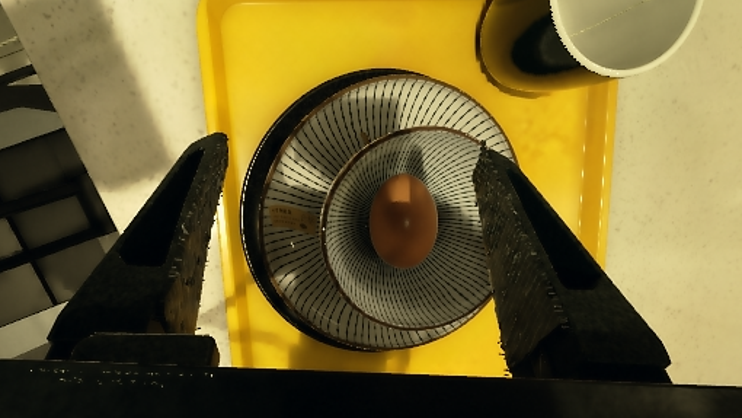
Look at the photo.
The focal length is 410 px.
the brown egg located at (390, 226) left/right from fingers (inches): 1.2 right
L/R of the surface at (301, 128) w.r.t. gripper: left
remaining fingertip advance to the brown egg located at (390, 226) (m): 0.070
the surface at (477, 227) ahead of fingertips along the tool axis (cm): 8.5
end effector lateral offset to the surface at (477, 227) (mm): 90 right
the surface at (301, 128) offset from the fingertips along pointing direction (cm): 12.1
